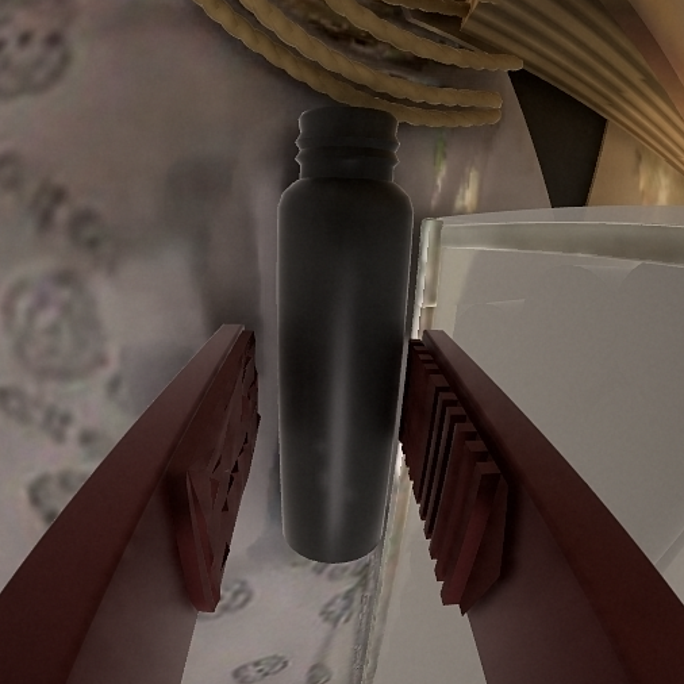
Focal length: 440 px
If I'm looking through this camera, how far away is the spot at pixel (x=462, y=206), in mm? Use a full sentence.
The distance from the camera to the spot at pixel (x=462, y=206) is 100 mm.

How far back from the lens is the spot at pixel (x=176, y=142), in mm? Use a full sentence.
The estimated depth of the spot at pixel (x=176, y=142) from the camera is 67 mm.

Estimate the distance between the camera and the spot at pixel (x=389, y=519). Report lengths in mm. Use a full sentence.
From where the picture was taken, the spot at pixel (x=389, y=519) is about 117 mm away.

